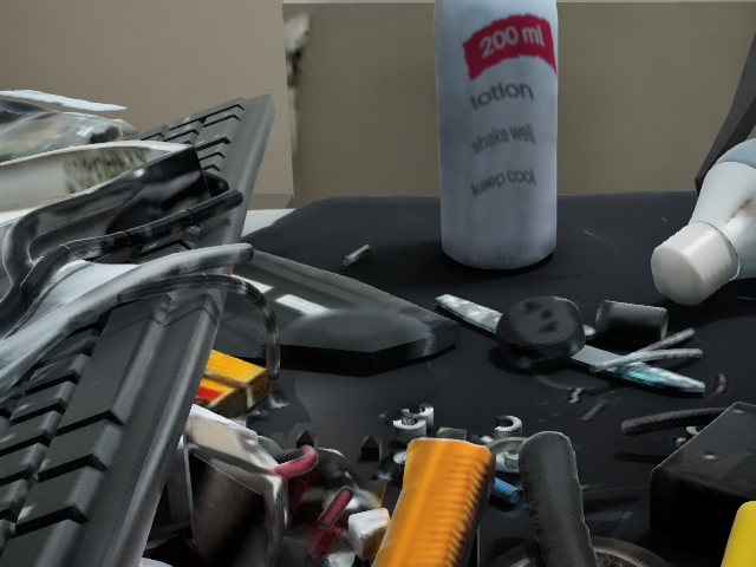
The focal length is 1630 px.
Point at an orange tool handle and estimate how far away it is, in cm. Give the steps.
Position in the image: (466, 471)
Endpoints: (400, 493), (481, 517)
Apparent size = sqrt((481 - 400)^2 + (517 - 493)^2) = 84 px
True size: about 2.3 cm
Depth = focal length * true size / apparent size = 1630 * 2.3 / 84 = 44.6 cm
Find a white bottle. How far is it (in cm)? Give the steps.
Position in the image: (519, 176)
Endpoints: (438, 134), (556, 134)
Apparent size = 556 - 438 = 118 px
True size: about 4.6 cm
Depth = focal length * true size / apparent size = 1630 * 4.6 / 118 = 63.5 cm
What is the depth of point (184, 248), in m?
0.512
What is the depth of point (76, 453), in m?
0.377
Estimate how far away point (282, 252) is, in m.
0.681
